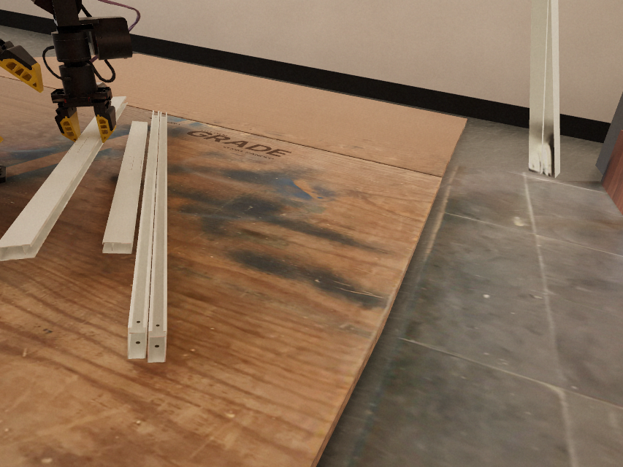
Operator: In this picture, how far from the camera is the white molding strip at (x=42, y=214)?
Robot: 680 mm
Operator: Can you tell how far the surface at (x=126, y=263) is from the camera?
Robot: 739 mm
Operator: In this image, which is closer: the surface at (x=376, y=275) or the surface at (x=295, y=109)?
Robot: the surface at (x=376, y=275)
